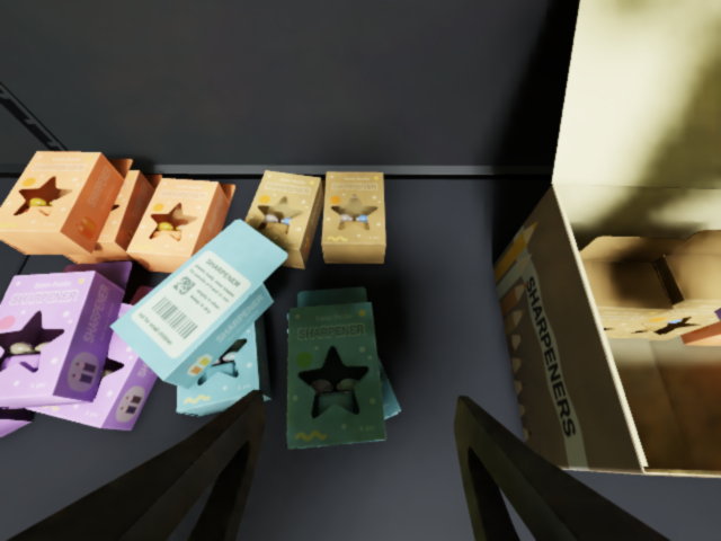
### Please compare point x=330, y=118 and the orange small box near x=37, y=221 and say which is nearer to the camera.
The orange small box near x=37, y=221.

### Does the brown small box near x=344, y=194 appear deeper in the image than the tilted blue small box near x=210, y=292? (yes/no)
Yes.

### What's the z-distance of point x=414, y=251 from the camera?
Roughly 296 millimeters.

